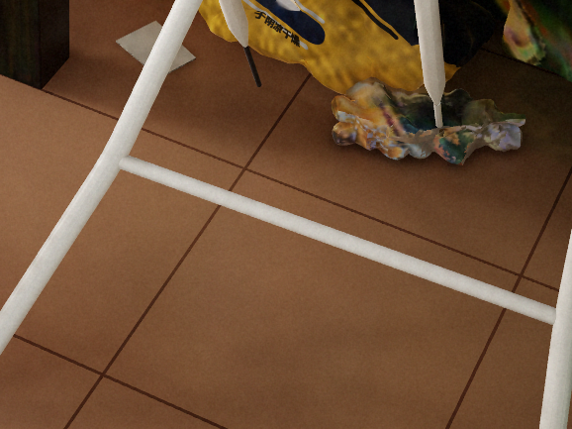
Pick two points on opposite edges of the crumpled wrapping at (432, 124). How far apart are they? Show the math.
Actual span ≈ 20.1 cm
Opposite edges: (332, 111), (522, 136)
Span in pixels = √((522 − 332)² + (136 − 111)²) = 192 px
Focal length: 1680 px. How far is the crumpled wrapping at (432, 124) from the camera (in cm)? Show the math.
Distance = focal length × actual span / span in pixels = 1680 × 20.1 / 192 = 175.9 cm
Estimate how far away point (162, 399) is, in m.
1.517
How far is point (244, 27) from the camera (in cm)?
168.3
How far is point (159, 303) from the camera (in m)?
1.601
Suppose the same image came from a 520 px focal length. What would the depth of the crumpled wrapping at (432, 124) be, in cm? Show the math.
Distance = focal length × actual span / span in pixels = 520 × 20.1 / 192 = 54.4 cm
